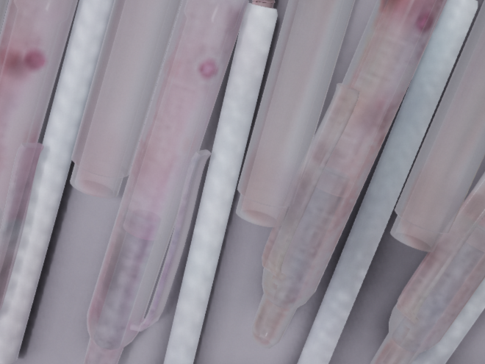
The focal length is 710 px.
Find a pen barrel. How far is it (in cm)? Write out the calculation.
Pixel: (121, 130)
Endpoints: (101, 46), (162, 65)
Apparent size = sqrt((162 - 101)**2 + (65 - 46)**2) = 64 px
Actual size ~ 1.1 cm
Distance = focal length * actual size / apparent size = 710 * 1.1 / 64 = 12.2 cm
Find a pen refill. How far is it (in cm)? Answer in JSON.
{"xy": [187, 340], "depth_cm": 14.4}
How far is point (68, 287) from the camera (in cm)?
14.5
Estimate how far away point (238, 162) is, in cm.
13.2
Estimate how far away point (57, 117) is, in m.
0.13
